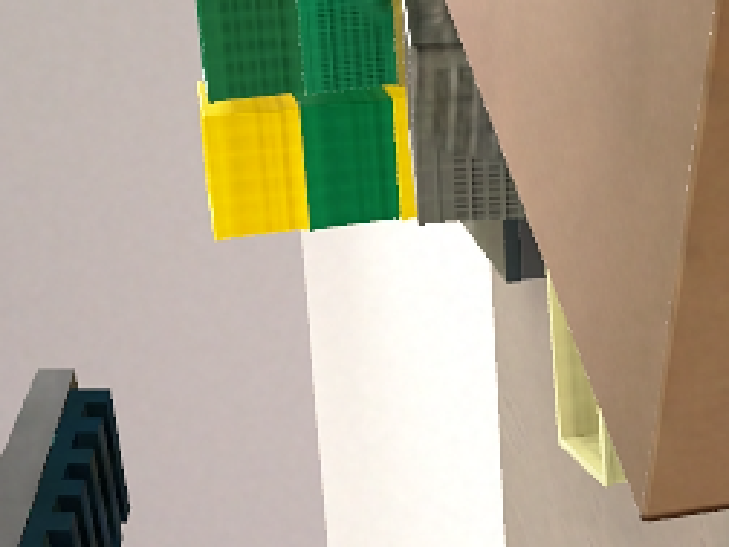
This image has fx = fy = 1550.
Is point (718,270) nearer to the camera than point (111,470), or the other way round?
point (111,470)
At what distance from the camera does point (695,484) appear?
39.3 cm
Tell me how far into the scene point (551,111) sits, measured from the camera.
44.5 cm
